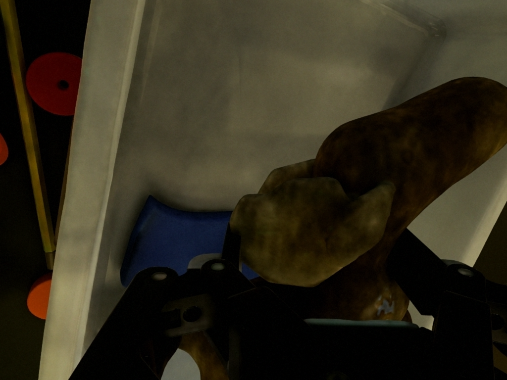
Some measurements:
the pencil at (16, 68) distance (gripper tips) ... 0.18 metres.
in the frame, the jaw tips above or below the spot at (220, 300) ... Above.
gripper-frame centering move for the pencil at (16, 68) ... Left by 0.16 metres / up by 0.08 metres.
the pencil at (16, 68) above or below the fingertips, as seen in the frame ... Above.
